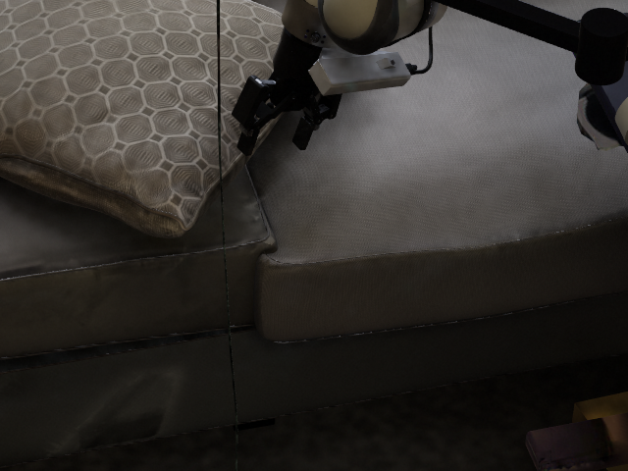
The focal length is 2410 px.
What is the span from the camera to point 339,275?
122.03 inches

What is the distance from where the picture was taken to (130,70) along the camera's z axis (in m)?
3.030

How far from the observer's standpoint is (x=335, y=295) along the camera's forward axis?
10.243 feet

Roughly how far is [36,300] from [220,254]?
0.240 metres

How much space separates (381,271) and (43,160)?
46.0cm

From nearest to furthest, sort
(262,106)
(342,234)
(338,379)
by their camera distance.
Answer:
(262,106) → (342,234) → (338,379)

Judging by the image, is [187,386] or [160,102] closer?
[160,102]

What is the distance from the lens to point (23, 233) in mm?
3047

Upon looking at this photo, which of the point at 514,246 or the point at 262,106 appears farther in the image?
the point at 514,246

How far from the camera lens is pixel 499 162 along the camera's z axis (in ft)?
10.462

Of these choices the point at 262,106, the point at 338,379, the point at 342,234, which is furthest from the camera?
the point at 338,379

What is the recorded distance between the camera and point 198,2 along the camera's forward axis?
124.63 inches

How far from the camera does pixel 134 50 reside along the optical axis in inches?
120.08

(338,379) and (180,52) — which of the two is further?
(338,379)

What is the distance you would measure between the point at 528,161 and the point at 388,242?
0.232 meters

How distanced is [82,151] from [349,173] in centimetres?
38.2

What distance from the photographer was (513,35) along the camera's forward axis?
3397 millimetres

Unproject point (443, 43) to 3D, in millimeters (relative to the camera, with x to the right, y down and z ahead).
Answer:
(181, -269, 3378)

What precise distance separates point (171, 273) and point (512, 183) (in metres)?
0.473

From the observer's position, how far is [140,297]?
3.074 metres

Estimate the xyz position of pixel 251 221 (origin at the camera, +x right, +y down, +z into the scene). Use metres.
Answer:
(-0.080, -0.018, 3.100)

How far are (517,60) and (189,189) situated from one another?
624 millimetres

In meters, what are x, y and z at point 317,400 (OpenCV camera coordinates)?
(0.005, 0.229, 3.331)
